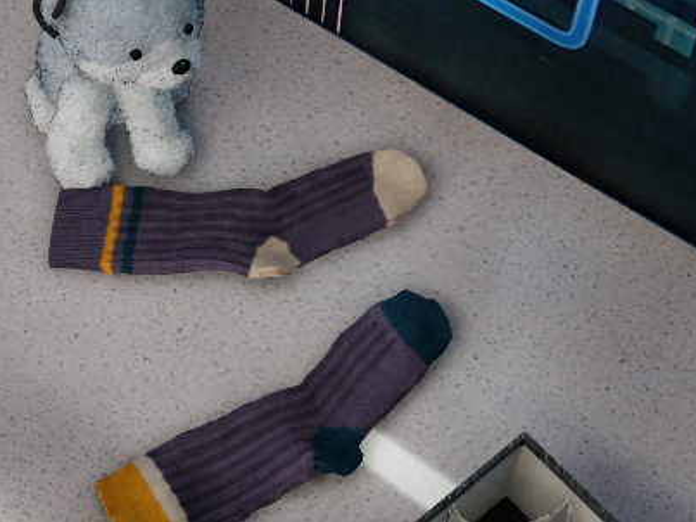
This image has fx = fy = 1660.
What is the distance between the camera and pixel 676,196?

4.8 feet

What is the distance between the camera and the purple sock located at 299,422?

4.4 feet

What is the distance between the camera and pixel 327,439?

4.4 feet

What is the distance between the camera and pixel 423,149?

5.0 feet

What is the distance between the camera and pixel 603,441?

4.5 feet

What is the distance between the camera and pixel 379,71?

5.1 feet

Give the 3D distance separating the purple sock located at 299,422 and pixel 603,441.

0.8 feet

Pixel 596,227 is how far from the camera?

4.9 feet

